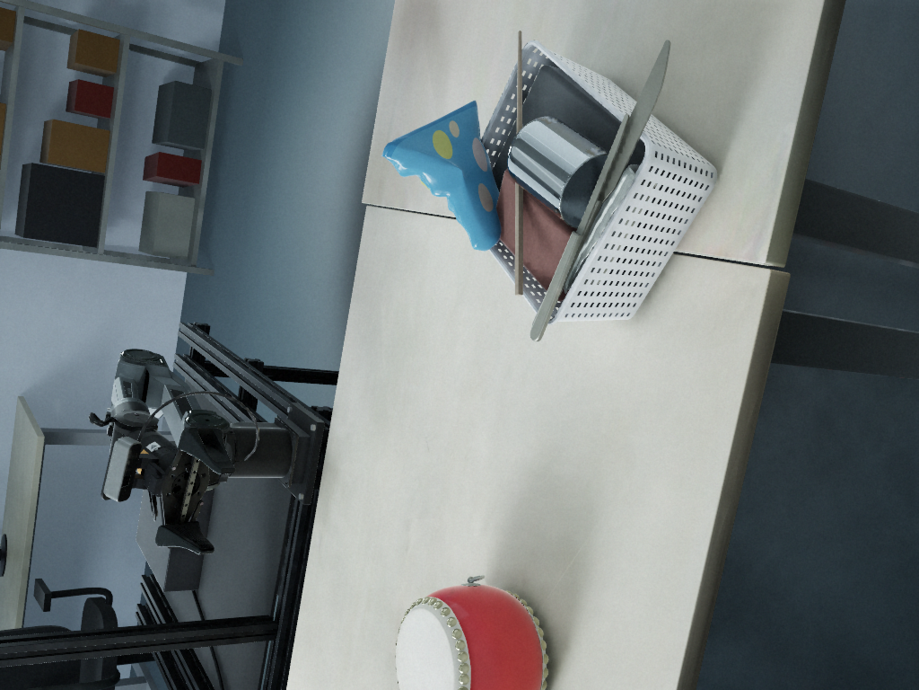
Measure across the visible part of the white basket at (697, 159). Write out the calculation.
True size ≈ 16.5 cm
Edges: (597, 320), (686, 142)
Size in pixels = √((686 - 597)² + (320 - 142)²) = 199 px
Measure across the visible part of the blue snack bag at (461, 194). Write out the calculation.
True size ≈ 12.6 cm
Edges: (427, 124), (488, 249)
Size in pixels = √((488 - 427)² + (249 - 124)²) = 139 px
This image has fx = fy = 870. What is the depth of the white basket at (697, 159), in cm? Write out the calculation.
Distance = focal length · true size / size in pixels = 870 · 16.5 / 199 = 72.1 cm
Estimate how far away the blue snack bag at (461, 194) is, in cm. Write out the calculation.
Distance = focal length · true size / size in pixels = 870 · 12.6 / 139 = 78.9 cm
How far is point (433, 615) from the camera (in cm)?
81.2
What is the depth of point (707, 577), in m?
0.69
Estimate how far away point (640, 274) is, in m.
0.74
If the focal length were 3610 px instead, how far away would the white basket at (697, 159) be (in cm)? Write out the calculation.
Distance = focal length · true size / size in pixels = 3610 · 16.5 / 199 = 299.3 cm
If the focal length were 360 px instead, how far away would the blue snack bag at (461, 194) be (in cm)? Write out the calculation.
Distance = focal length · true size / size in pixels = 360 · 12.6 / 139 = 32.6 cm
